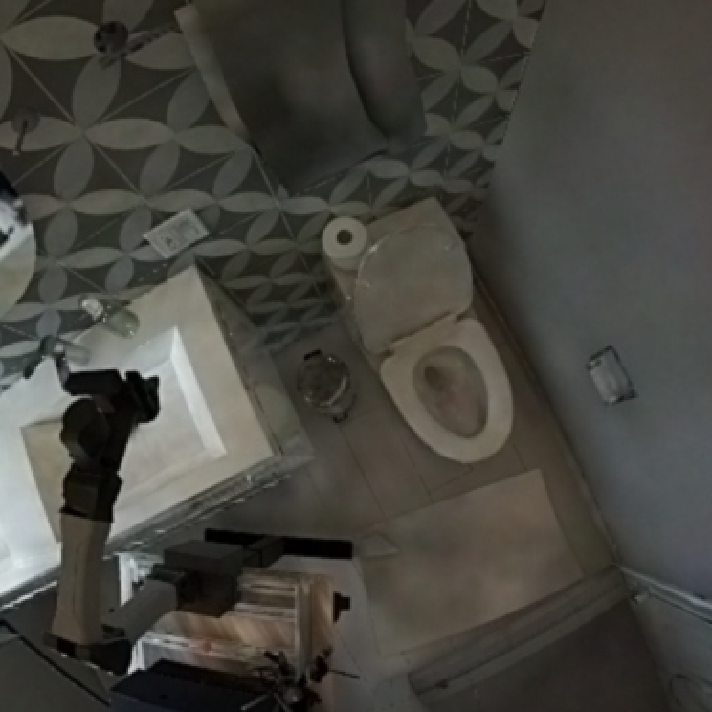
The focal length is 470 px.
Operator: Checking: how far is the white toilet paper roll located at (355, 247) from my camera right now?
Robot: roughly 1.149 metres
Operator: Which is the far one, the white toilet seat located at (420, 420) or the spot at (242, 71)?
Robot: the white toilet seat located at (420, 420)
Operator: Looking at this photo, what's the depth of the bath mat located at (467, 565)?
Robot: roughly 1.656 metres
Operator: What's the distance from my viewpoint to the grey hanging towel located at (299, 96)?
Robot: roughly 0.632 metres
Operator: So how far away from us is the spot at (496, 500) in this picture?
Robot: roughly 1.706 metres
